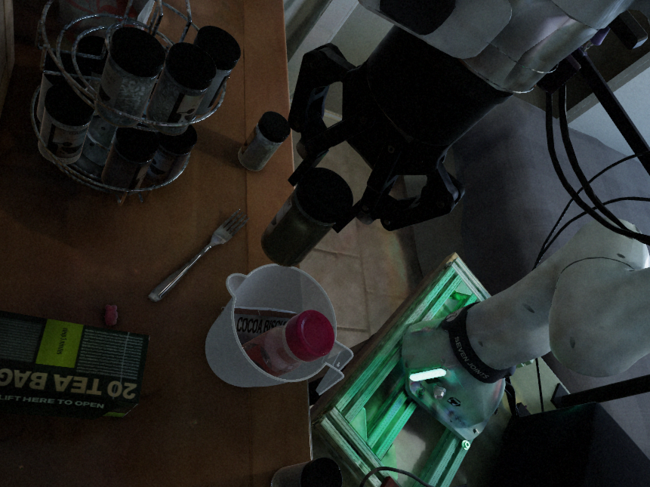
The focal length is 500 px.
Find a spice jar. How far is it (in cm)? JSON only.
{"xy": [327, 194], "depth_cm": 38.6}
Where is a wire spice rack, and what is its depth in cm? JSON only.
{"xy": [45, 47], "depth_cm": 45.6}
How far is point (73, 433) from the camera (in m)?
0.498
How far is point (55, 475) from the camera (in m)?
0.477
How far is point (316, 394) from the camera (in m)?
1.092
